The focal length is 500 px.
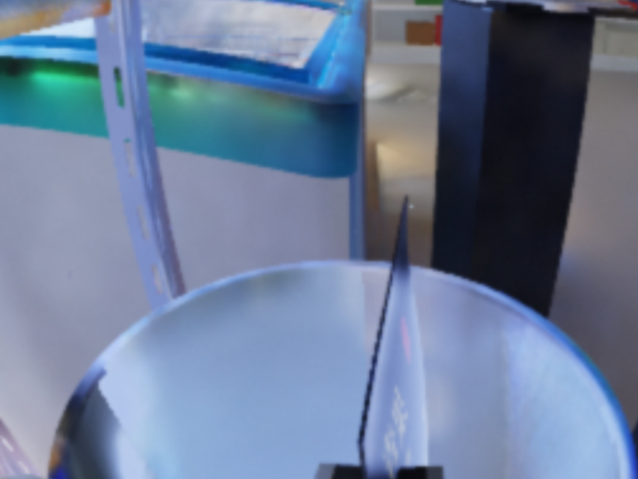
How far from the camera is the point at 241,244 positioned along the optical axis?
16.63 inches

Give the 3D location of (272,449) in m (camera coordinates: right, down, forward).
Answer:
(-0.037, 0.148, 0.336)

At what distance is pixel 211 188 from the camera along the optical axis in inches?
15.66

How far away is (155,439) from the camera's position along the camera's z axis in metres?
0.25

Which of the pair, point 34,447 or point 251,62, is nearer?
point 251,62

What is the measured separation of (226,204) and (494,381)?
0.805 ft

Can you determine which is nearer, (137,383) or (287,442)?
(137,383)

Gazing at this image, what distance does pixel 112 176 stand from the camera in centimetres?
40.1

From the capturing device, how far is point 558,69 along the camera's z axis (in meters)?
0.50

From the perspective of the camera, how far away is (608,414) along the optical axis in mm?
173

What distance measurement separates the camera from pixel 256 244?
42.1 cm

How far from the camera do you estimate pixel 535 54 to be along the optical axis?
1.592ft

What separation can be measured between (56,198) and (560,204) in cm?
57.5

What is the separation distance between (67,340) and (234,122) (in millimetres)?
335

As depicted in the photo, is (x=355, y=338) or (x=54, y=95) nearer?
(x=355, y=338)

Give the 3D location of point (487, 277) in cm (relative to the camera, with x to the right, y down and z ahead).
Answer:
(21.7, 5.3, 63.2)

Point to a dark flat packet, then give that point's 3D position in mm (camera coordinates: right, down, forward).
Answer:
(396, 340), at (25, 34, 165)

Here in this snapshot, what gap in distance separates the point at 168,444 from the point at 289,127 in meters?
0.23
